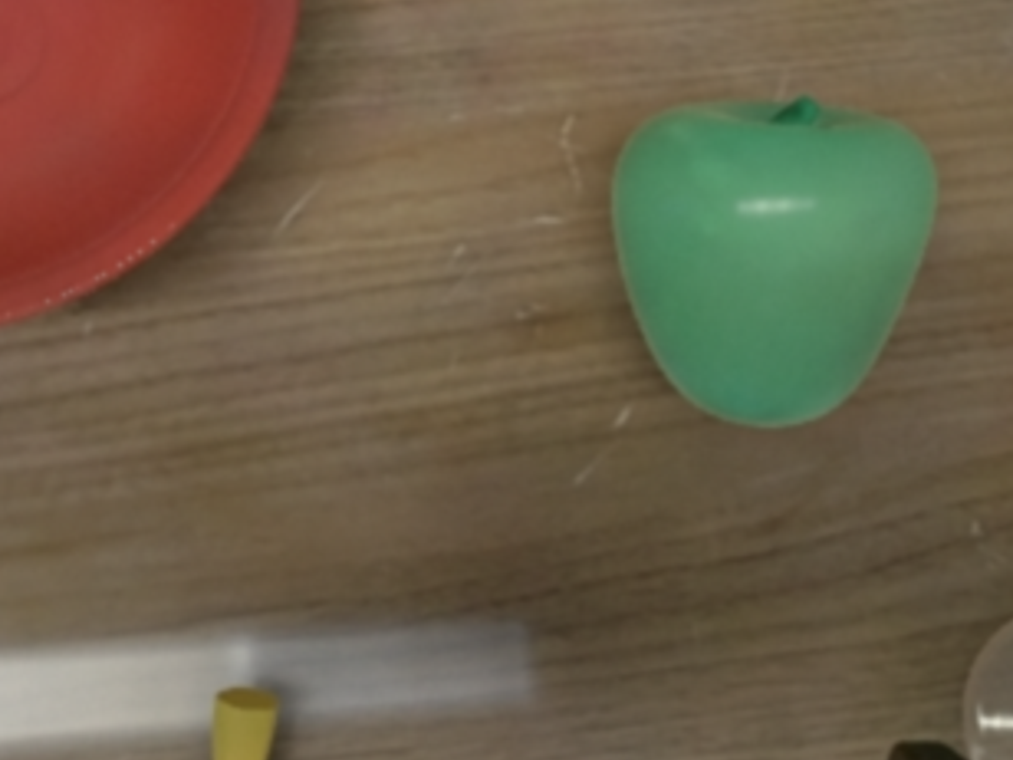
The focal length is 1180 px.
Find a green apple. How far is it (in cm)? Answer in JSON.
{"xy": [784, 241], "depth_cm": 23.8}
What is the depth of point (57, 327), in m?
0.289
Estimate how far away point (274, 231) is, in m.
0.298
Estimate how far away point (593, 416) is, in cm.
29.6
